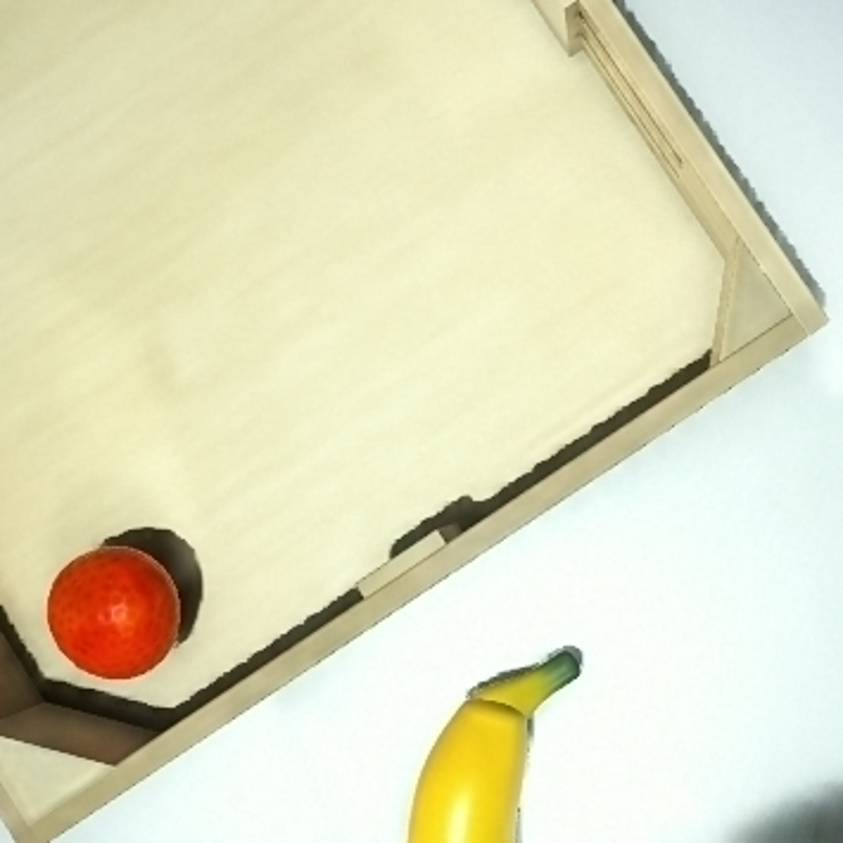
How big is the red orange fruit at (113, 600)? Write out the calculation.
True span: about 4.3 cm
Endpoints: (113, 546), (113, 679)
Span in the image = 679 - 546 = 133 px
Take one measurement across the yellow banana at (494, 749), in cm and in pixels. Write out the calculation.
True span: about 3.0 cm
Endpoints: (442, 729), (526, 762)
Span in the image = sqrt((526 - 442)^2 + (762 - 729)^2) = 90 px
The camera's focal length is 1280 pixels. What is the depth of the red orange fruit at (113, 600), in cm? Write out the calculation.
Distance from the camera = focal length * true span / span in the image = 1280 * 4.3 / 133 = 41.4 cm
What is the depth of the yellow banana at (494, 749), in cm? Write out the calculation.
Distance from the camera = focal length * true span / span in the image = 1280 * 3.0 / 90 = 42.7 cm
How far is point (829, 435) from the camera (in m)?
0.443
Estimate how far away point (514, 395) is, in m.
0.443
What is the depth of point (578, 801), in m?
0.441
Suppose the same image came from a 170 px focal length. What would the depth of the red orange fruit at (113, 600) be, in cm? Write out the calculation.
Distance from the camera = focal length * true span / span in the image = 170 * 4.3 / 133 = 5.5 cm
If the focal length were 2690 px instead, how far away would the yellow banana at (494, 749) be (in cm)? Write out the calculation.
Distance from the camera = focal length * true span / span in the image = 2690 * 3.0 / 90 = 89.7 cm
